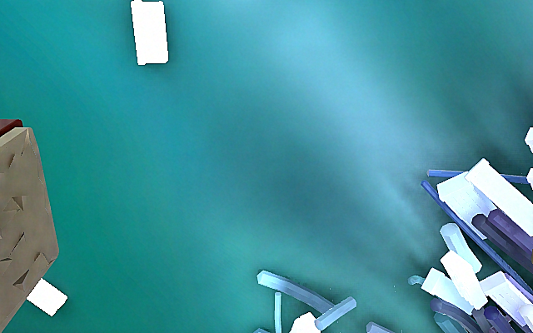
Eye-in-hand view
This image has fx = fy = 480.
Would the gripper still be short of the white connector housing @ (156, 50) after advancing 20 cm in the direction it points?
Answer:
No
Tell me the along-axis distance from the gripper's tips to the point at (251, 306). (in centimeters)
Answer:
10.1 cm
Along the approach direction, how far must the gripper still advance to reach the point at (241, 256)? (in centimeters)
Answer:
10.1 cm
hand lined up w/ the white connector housing @ (156, 50) to within 2 cm?
Answer:
No
Measured only along the gripper's pointing direction, how far away from the fingertips is the point at (286, 9)? (in centimeters)
Answer:
10.1 cm
Is the point at (251, 306) located at the right of the gripper, in this picture?
Answer:
No
pointing line of jaws within 3.4 cm of the point at (241, 256)
Answer:
No
Within 3.9 cm, is the end effector aimed at the point at (286, 9)?
Answer:
Yes
